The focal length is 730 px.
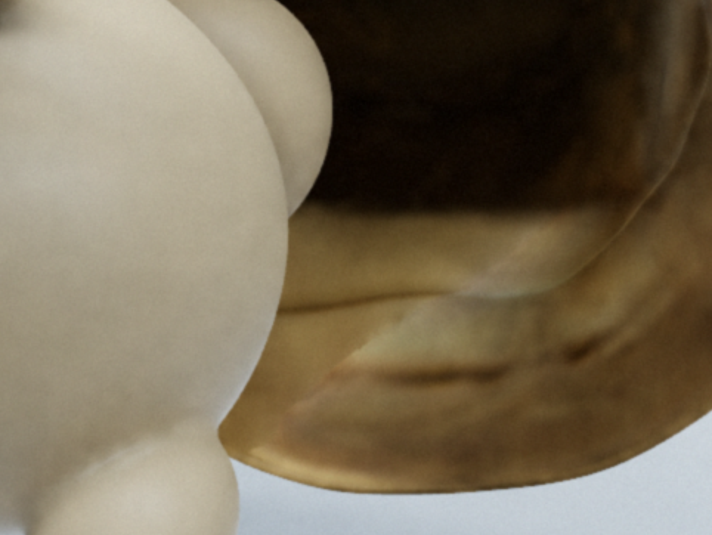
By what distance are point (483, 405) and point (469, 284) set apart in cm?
1.8

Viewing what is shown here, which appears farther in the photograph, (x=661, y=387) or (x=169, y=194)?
(x=661, y=387)

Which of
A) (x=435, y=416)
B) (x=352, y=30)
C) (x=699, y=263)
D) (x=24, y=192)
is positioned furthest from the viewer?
(x=352, y=30)

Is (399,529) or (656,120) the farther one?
(399,529)

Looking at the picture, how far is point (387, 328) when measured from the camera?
0.327ft

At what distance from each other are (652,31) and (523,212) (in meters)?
0.031

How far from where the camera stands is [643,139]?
89mm

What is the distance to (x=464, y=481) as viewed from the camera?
91 mm

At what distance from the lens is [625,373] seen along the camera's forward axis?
0.084 meters

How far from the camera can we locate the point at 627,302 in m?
0.085

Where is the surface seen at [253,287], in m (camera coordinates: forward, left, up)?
(0.033, 0.005, -0.001)

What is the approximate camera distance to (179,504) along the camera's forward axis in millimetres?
30

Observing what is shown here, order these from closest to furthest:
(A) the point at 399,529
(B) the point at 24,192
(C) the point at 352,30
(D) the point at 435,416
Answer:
1. (B) the point at 24,192
2. (D) the point at 435,416
3. (C) the point at 352,30
4. (A) the point at 399,529

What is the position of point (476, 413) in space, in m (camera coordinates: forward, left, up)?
(0.093, -0.015, -0.018)

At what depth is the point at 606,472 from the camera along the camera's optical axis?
9.04 inches

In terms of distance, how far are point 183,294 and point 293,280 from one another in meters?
0.072

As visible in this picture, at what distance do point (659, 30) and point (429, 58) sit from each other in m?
0.044

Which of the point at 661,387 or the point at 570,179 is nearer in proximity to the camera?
the point at 661,387

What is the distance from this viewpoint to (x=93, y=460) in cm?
3.0

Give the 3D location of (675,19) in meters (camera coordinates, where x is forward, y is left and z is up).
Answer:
(0.079, -0.036, 0.028)

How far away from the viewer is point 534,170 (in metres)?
0.113

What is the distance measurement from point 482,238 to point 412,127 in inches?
1.14
